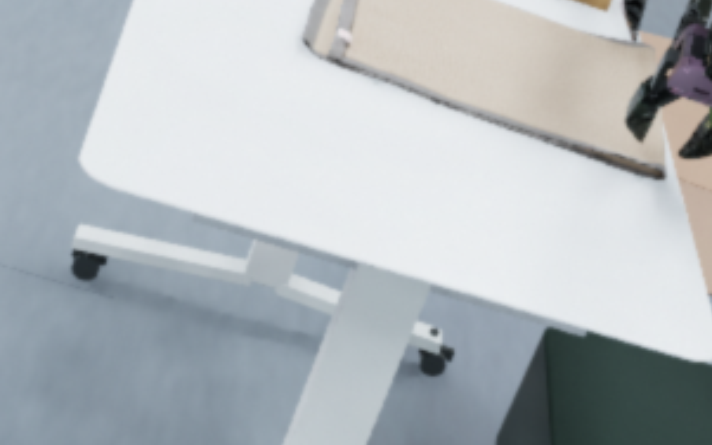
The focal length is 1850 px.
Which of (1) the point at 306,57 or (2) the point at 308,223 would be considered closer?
(2) the point at 308,223

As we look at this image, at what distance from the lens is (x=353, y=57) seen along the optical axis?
1.921 m

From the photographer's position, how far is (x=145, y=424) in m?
2.630

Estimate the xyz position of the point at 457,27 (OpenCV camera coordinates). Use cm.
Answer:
(11.5, -22.1, 209.0)

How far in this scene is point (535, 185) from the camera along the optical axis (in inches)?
71.96

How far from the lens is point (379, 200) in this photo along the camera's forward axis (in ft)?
5.568

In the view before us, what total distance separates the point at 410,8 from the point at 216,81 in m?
0.370

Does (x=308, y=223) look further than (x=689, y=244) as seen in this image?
No

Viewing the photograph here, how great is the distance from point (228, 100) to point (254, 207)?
190 millimetres

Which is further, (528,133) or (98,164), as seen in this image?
(528,133)

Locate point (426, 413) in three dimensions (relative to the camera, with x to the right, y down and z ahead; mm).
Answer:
(110, 295, 2865)

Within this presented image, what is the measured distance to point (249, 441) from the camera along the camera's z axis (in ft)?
8.759

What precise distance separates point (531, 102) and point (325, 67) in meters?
0.234

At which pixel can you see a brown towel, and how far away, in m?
[370, 3], 2.057 m

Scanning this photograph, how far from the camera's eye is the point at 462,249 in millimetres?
1668

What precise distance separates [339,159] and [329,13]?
0.322m

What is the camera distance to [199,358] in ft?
9.203

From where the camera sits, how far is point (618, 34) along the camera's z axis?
2.263 m
